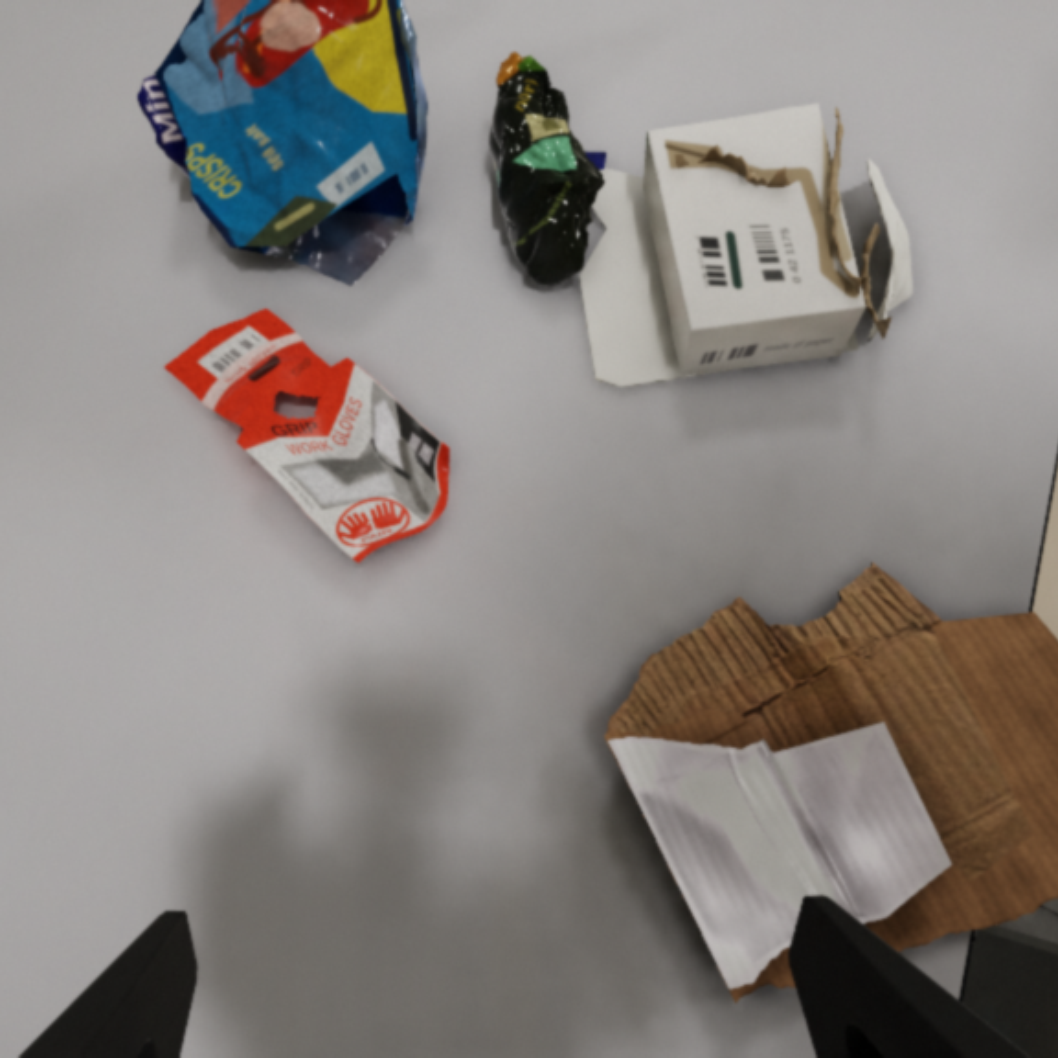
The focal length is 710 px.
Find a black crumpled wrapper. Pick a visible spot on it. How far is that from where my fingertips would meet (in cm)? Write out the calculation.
Where the fingertips would meet: at (492, 930), depth ≈ 10.5 cm
Black crumpled wrapper: at (559, 212), depth ≈ 29.4 cm
Forward = object depth - fingertip depth = 29.4 - 10.5 = 18.9 cm
Right of the fingertips ≈ 3.8 cm
Down from the fingertips ≈ -19.0 cm
Total distance = sqrt(forward^2 + right^2 + down^2) = sqrt(18.9^2 + 3.8^2 + (-19.0)^2) = 27.1 cm
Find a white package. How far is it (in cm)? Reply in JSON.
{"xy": [697, 300], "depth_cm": 26.3}
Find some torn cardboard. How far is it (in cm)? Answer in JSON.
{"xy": [787, 757], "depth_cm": 21.6}
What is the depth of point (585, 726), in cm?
24.8
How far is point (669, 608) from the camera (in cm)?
25.7
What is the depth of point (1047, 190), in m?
0.289
